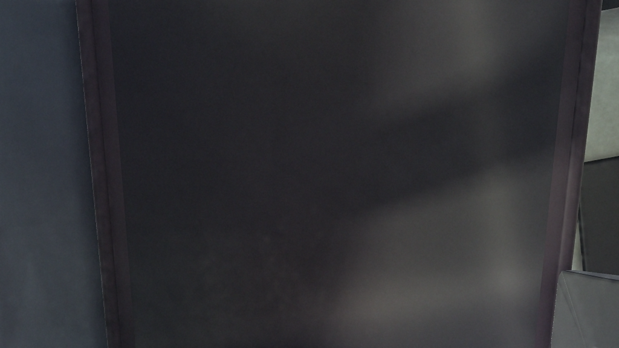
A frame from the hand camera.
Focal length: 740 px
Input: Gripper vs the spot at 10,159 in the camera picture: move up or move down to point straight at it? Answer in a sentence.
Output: It has to go up to point at the spot at 10,159.
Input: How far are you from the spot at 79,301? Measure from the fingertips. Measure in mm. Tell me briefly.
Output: Around 36 mm, I'd say.
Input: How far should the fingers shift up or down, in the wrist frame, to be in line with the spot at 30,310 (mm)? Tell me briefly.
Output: Target offset 6 mm down.
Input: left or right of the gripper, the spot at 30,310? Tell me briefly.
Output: Left, as far as I can tell.
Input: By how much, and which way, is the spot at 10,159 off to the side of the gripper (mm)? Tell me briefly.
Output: Something like 43 mm to the left.
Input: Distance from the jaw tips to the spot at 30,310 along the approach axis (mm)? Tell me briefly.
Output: Something like 12 mm.
